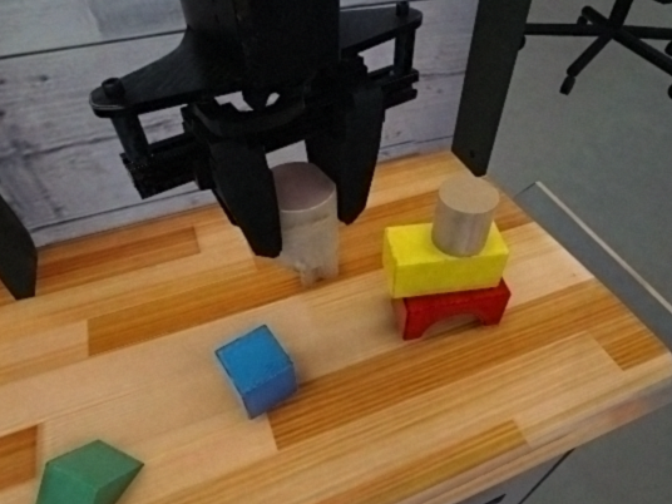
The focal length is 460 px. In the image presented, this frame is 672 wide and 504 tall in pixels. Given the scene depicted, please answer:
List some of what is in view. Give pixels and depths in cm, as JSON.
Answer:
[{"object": "red arch block", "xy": [423, 307], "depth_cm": 24.4}, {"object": "green block", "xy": [68, 492], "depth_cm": 19.8}, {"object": "yellow block", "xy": [421, 272], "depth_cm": 23.5}, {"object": "blue cube", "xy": [258, 352], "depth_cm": 22.9}, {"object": "wooden cylinder", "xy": [301, 252], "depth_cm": 17.2}]

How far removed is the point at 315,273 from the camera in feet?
0.960

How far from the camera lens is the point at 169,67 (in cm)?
12.8

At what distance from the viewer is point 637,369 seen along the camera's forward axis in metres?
0.246

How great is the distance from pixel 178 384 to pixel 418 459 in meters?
0.133

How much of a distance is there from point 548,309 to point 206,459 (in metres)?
0.213

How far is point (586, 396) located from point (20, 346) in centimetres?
31.8

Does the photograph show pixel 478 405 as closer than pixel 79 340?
Yes

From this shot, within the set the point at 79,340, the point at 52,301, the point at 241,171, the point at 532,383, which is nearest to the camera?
the point at 241,171

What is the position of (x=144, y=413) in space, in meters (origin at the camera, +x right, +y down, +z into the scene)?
(-0.099, 0.084, 0.238)

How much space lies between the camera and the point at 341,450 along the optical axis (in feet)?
0.724

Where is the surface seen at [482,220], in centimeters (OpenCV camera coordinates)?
(6.8, -1.4, 21.3)

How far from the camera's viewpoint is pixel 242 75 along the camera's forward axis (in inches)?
4.87

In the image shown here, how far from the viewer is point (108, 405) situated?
242mm

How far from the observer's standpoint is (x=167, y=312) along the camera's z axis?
284 millimetres

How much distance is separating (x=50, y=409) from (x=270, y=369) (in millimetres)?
121

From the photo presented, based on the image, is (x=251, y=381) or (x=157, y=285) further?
(x=157, y=285)

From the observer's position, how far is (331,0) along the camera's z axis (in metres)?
0.122
